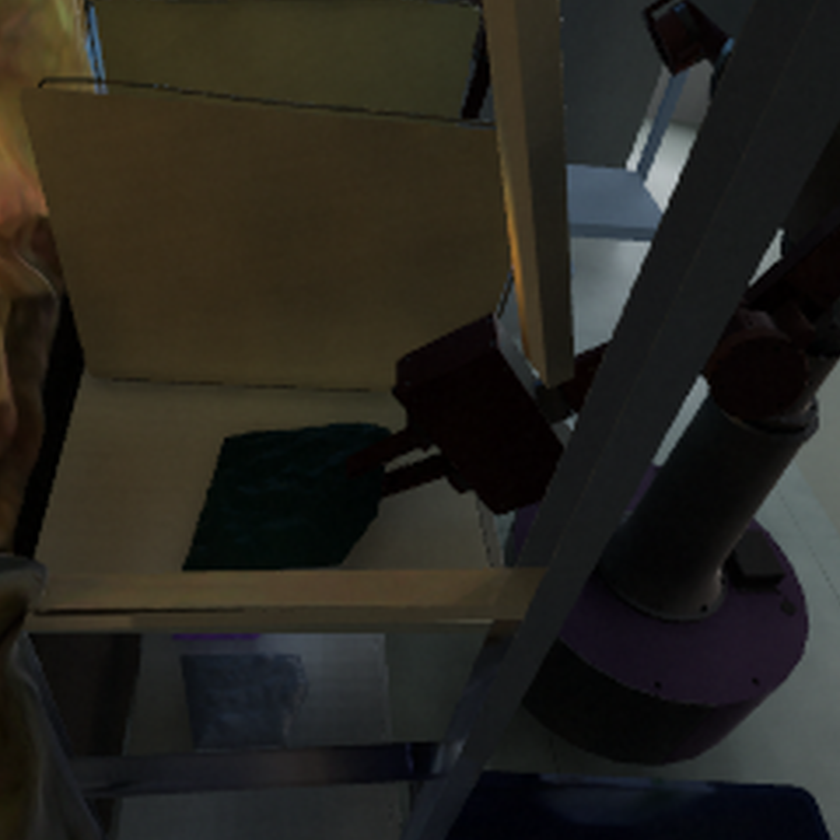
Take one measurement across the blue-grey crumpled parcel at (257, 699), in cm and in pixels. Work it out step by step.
Physical size ≈ 17.1 cm
Opposite edges: (185, 704), (304, 697)
Size in pixels = √((304 - 185)² + (704 - 697)²) = 119 px
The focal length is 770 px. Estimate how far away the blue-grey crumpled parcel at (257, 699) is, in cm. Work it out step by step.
Depth = focal length × physical size / size in pixels = 770 × 17.1 / 119 = 110.6 cm
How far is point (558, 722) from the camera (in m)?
1.435
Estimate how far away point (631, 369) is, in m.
0.424
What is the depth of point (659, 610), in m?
1.368
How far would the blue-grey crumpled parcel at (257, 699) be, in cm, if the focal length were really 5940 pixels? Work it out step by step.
Depth = focal length × physical size / size in pixels = 5940 × 17.1 / 119 = 853.6 cm
